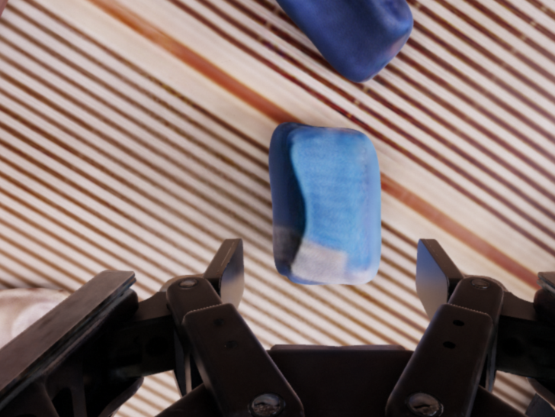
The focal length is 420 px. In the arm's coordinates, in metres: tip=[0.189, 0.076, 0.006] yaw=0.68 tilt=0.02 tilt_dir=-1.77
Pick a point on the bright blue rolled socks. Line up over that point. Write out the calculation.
Bright blue rolled socks: pixel (343, 233)
Going straight down, the gripper lands at: (329, 234)
Gap right in the image ~ 0.006 m
Gap up in the image ~ 0.000 m
Image right, in the arm's axes = (cos(yaw), sin(yaw)) = (cos(0.68), sin(0.68)) = (0.778, 0.629)
Image up, in the arm's axes = (-sin(yaw), cos(yaw)) = (-0.629, 0.778)
Move = gap right * image right + gap up * image up = 0.006 * (0.778, 0.629) + 0.000 * (-0.629, 0.778) = (0.005, 0.004) m
New position = tip + move = (0.189, 0.076) + (0.005, 0.004) = (0.194, 0.080) m
Length of the move = sqrt(0.005**2 + 0.004**2) = 0.006 m
Lined up before the move (within 0.02 m)? 0.006 < 0.02, so yes
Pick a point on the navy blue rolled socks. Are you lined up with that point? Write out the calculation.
Navy blue rolled socks: pixel (332, 7)
Going straight down, the gripper lands at: (329, 234)
Gap right in the image ~ 0.002 m
Gap up in the image ~ 0.099 m
Image right, in the arm's axes = (cos(yaw), sin(yaw)) = (cos(0.68), sin(0.68)) = (0.778, 0.629)
Image up, in the arm's axes = (-sin(yaw), cos(yaw)) = (-0.629, 0.778)
Move = gap right * image right + gap up * image up = 0.002 * (0.778, 0.629) + 0.099 * (-0.629, 0.778) = (-0.061, 0.078) m
New position = tip + move = (0.189, 0.076) + (-0.061, 0.078) = (0.128, 0.154) m
Length of the move = sqrt((-0.061)**2 + 0.078**2) = 0.099 m
Lined up (within 0.02 m)? 0.099 >= 0.02, so no
